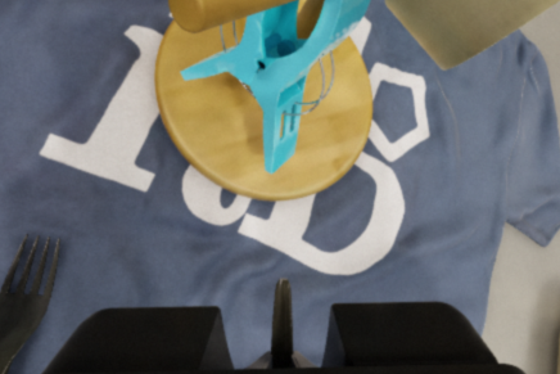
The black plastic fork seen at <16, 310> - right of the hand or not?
No
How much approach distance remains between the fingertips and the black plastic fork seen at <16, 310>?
~3.0 centimetres
